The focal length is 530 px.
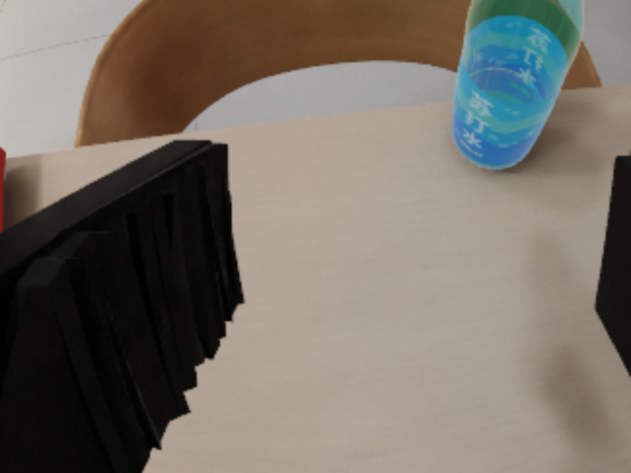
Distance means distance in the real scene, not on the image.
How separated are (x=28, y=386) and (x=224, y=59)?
1.798ft

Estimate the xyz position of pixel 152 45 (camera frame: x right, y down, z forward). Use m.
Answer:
(-0.167, -0.179, 0.487)

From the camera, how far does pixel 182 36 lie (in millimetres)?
499

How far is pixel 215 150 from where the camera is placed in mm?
79

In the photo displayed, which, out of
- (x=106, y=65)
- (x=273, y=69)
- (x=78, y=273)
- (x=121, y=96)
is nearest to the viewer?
(x=78, y=273)

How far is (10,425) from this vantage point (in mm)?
38

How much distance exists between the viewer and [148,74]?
0.51 m

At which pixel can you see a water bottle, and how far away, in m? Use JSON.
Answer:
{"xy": [522, 20], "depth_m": 0.198}

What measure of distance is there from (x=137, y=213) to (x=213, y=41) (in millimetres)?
513

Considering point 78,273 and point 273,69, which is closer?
point 78,273

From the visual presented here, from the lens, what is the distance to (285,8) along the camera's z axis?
51.0 cm

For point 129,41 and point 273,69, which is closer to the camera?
point 129,41

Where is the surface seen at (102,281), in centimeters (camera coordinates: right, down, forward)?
(-2.1, 0.5, 5.0)

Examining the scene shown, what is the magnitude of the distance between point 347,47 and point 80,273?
56.0cm

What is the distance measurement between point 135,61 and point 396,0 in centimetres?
27.1

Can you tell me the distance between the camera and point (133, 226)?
0.184ft

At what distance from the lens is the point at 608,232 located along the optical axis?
72mm

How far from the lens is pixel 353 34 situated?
54.3cm
